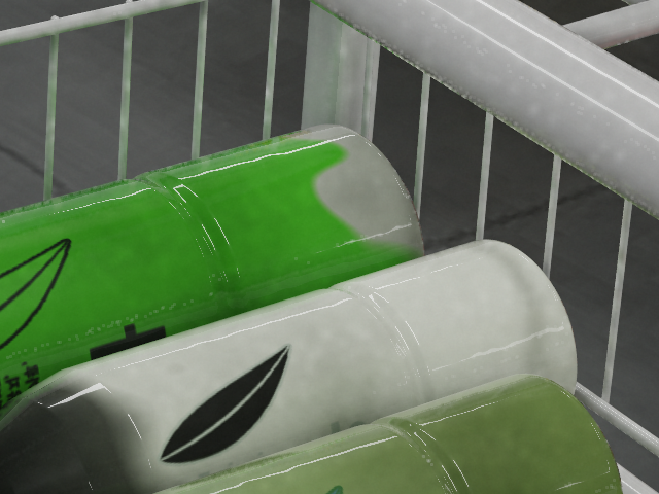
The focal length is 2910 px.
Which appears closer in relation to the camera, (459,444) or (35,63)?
(459,444)

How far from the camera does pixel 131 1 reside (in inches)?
29.15

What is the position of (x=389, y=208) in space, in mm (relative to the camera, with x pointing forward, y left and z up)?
(744, -15, 10)

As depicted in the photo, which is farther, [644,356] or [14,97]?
[14,97]

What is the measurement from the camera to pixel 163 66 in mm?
1786

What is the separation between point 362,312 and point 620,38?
1.211 feet

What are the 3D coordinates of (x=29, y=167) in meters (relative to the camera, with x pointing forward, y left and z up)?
(1.658, 0.171, 0.045)

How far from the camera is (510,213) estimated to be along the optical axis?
64.81 inches

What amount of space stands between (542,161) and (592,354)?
220 millimetres

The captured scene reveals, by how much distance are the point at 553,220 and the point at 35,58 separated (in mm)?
1086

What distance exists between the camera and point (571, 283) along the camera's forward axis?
1.58 metres

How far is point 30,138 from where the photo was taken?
1.69 m

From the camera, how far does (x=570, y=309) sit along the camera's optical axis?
5.101 ft

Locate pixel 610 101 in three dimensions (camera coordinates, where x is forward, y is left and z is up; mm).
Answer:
(303, -29, 15)

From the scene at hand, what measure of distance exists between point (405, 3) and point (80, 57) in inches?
58.09

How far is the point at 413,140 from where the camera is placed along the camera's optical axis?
5.641 ft

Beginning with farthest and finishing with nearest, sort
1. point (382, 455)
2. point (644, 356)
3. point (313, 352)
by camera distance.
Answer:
point (644, 356)
point (313, 352)
point (382, 455)

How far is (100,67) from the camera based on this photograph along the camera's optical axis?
1.78m

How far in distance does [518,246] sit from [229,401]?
3.141 feet

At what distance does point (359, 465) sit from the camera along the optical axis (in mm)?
636

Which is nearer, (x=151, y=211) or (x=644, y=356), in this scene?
(x=151, y=211)

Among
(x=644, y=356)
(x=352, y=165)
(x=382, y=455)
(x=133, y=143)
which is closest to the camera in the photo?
(x=382, y=455)

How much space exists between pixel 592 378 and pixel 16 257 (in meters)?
0.83
